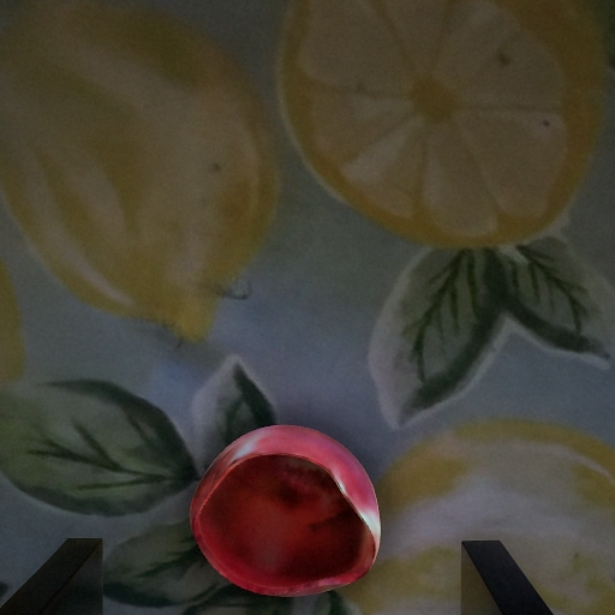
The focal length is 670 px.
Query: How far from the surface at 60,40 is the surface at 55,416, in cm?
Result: 9.0 cm
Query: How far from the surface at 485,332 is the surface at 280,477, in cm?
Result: 6.1 cm
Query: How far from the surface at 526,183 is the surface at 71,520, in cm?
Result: 13.8 cm
